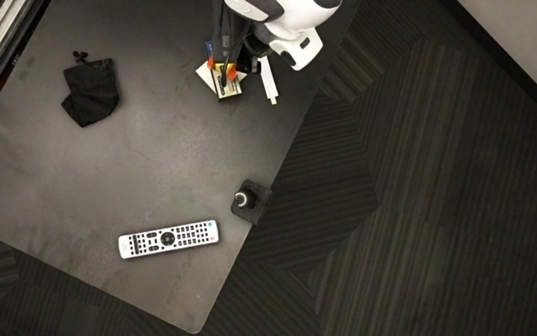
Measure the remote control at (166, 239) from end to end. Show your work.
Real size: about 20.4 cm
Edge pixels: (119, 248), (218, 230)
Size in the image = sqrt((218 - 119)^2 + (248 - 230)^2) = 101 px
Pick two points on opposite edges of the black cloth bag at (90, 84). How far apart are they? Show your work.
Real size: about 13.4 cm
Edge pixels: (89, 124), (92, 61)
Size in the image = sqrt((92 - 89)^2 + (124 - 61)^2) = 63 px
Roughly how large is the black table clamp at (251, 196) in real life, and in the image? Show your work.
Real size: about 7.8 cm
Edge pixels: (241, 218), (258, 184)
Size in the image = sqrt((258 - 241)^2 + (218 - 184)^2) = 38 px
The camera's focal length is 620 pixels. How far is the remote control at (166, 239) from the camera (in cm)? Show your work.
Depth = focal length * real size / size in the image = 620 * 20.4 / 101 = 125.2 cm
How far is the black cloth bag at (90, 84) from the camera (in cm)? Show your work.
Depth = focal length * real size / size in the image = 620 * 13.4 / 63 = 131.9 cm
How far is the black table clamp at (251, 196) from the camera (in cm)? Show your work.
Depth = focal length * real size / size in the image = 620 * 7.8 / 38 = 127.3 cm
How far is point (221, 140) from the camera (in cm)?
132.4
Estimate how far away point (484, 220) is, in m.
2.21
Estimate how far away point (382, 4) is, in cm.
225.7
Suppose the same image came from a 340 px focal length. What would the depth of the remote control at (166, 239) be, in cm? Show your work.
Depth = focal length * real size / size in the image = 340 * 20.4 / 101 = 68.7 cm
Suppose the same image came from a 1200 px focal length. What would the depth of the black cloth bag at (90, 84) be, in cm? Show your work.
Depth = focal length * real size / size in the image = 1200 * 13.4 / 63 = 255.2 cm
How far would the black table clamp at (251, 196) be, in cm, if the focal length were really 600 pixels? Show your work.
Depth = focal length * real size / size in the image = 600 * 7.8 / 38 = 123.2 cm
